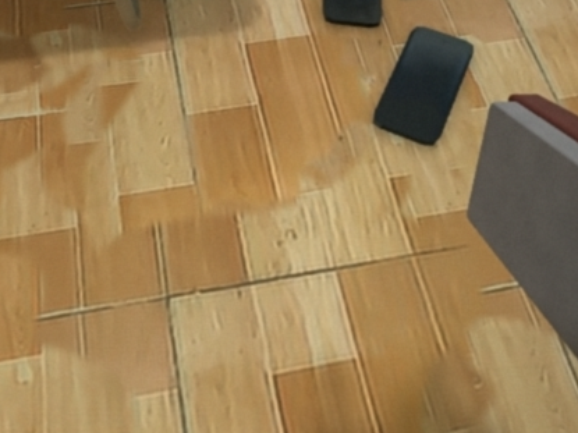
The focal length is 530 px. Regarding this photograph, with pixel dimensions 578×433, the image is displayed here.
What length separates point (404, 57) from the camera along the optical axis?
66.2 cm

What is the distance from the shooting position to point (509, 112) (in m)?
0.069

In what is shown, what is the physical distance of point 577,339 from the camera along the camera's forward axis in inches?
2.30

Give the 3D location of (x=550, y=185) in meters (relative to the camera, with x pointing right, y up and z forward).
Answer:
(0.028, 0.004, 0.061)

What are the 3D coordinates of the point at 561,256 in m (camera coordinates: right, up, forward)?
(0.028, -0.004, 0.060)

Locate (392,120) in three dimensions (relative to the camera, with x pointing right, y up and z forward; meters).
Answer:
(0.118, 0.114, 0.630)

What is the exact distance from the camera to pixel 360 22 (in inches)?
26.49

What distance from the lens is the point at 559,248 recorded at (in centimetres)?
6.0

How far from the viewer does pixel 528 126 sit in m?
0.065

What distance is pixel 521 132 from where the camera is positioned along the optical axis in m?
0.066

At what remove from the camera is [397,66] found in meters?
0.657

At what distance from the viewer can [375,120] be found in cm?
62.8
